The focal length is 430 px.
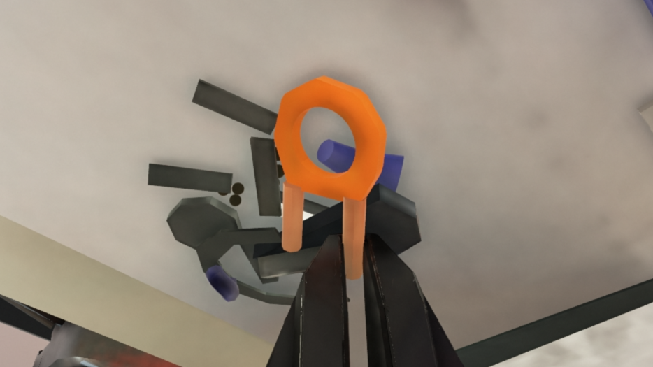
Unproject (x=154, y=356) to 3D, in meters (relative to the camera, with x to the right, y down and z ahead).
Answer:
(-0.104, 0.105, 0.259)

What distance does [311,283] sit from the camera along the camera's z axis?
8.4cm

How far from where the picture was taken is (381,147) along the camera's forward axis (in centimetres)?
9.1

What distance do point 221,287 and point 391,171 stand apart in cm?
6.4

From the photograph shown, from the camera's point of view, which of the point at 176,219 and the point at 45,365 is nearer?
the point at 176,219

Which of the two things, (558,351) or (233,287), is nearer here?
(233,287)

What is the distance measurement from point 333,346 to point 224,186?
0.058 m

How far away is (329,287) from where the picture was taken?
83 millimetres

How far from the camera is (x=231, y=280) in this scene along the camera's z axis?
0.132 m

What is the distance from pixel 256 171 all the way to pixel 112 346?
20.1 cm

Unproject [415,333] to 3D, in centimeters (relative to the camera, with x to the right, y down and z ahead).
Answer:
(1.5, 2.6, 7.4)

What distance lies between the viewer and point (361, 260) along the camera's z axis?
0.104m

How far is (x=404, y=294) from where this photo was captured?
81 millimetres

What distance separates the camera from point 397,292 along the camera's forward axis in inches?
3.21

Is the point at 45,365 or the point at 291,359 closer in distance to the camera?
the point at 291,359

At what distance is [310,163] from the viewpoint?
0.340 ft

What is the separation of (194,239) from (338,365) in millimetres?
75
